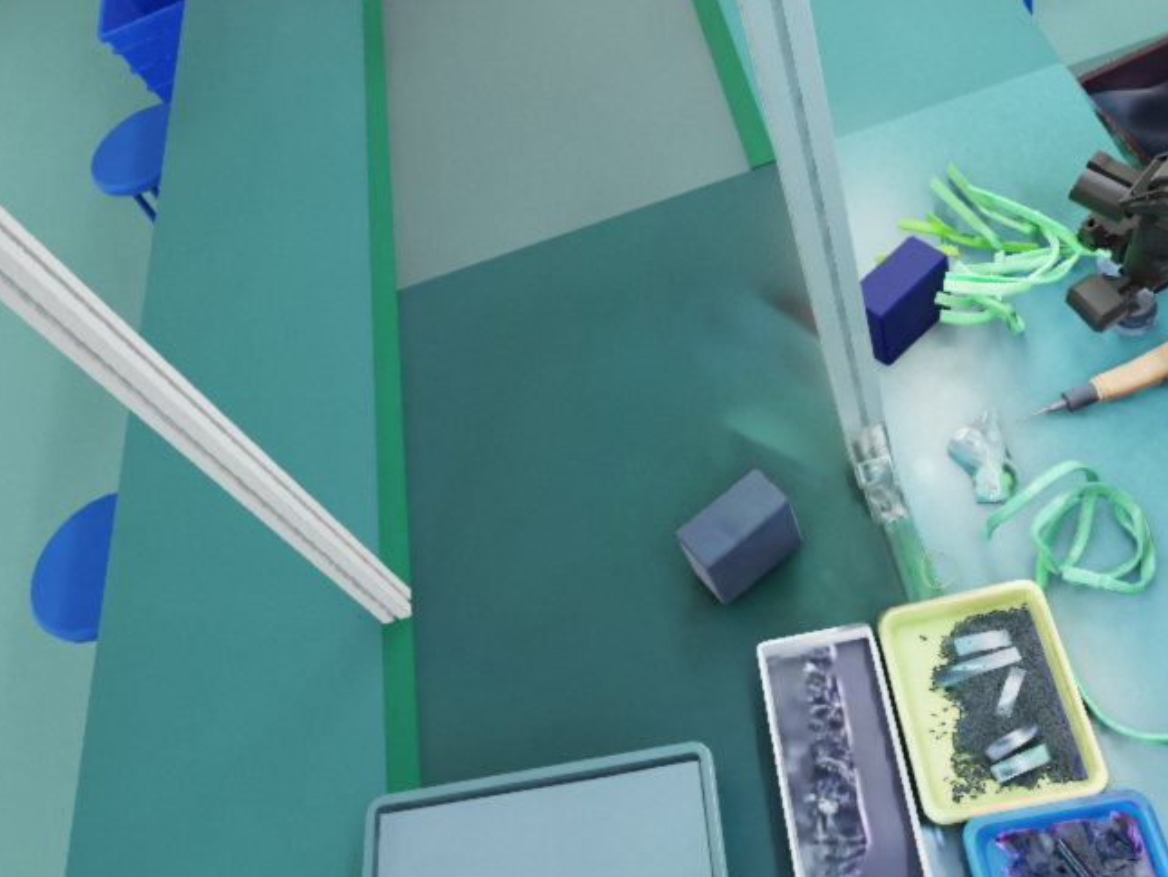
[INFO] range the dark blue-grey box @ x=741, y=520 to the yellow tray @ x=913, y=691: 0.26 metres
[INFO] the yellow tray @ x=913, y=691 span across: 0.18 metres
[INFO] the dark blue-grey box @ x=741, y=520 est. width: 0.14 metres
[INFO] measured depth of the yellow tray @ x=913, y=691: 1.19 metres
